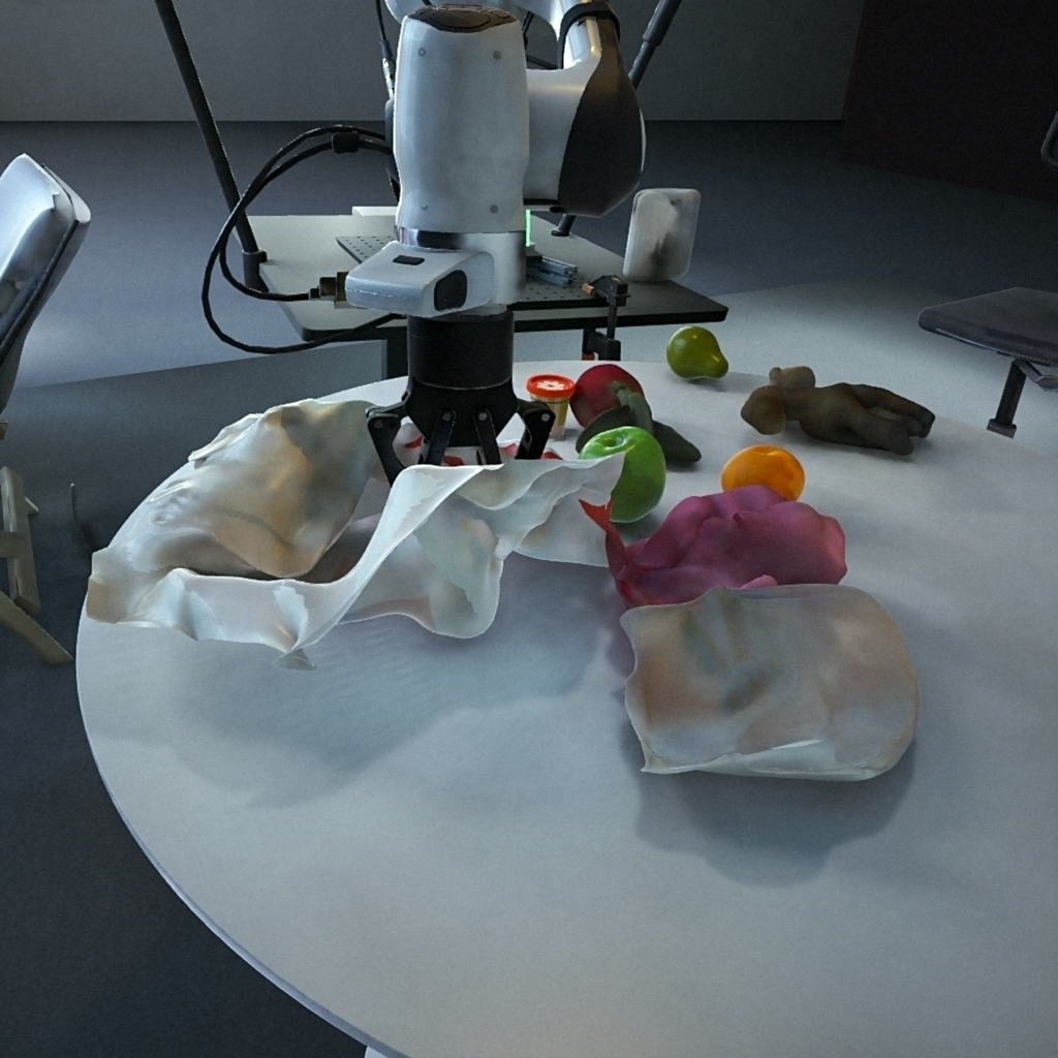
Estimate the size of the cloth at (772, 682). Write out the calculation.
True span ≈ 19.2 cm
Opposite edges: (625, 682), (917, 682)
Apparent span = 917 - 625 = 292 px
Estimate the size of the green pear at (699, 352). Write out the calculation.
True span ≈ 6.7 cm
Opposite edges: (666, 352), (720, 352)
Apparent span = 720 - 666 = 54 px
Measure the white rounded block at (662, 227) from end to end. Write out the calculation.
True span ≈ 13.5 cm
Opposite edges: (654, 280), (669, 188)
Apparent span = √((669 - 654)² + (280 - 188)²) = 93 px
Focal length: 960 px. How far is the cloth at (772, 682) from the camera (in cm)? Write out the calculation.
Depth = focal length · true span / apparent span = 960 · 19.2 / 292 = 63.1 cm
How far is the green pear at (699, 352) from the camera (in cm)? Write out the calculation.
Depth = focal length · true span / apparent span = 960 · 6.7 / 54 = 119.1 cm
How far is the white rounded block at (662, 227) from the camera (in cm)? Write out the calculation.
Depth = focal length · true span / apparent span = 960 · 13.5 / 93 = 139.4 cm
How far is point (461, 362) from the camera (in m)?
0.65
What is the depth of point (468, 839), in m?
0.53
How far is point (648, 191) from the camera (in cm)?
141.1
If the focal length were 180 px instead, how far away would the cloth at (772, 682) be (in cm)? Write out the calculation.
Depth = focal length · true span / apparent span = 180 · 19.2 / 292 = 11.8 cm
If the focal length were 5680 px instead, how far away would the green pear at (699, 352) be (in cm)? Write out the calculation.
Depth = focal length · true span / apparent span = 5680 · 6.7 / 54 = 704.7 cm
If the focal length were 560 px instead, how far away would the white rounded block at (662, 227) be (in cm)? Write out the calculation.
Depth = focal length · true span / apparent span = 560 · 13.5 / 93 = 81.3 cm
